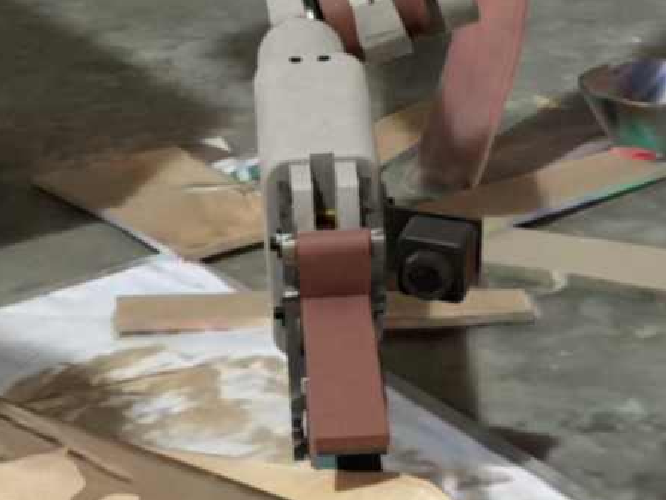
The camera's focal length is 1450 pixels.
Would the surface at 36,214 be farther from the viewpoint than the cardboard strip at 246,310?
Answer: Yes.
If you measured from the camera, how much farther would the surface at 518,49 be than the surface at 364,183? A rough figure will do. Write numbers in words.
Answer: Thirty-two centimetres.
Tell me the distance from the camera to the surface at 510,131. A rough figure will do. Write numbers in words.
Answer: Ninety-four centimetres.
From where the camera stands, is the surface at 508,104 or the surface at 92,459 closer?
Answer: The surface at 92,459.
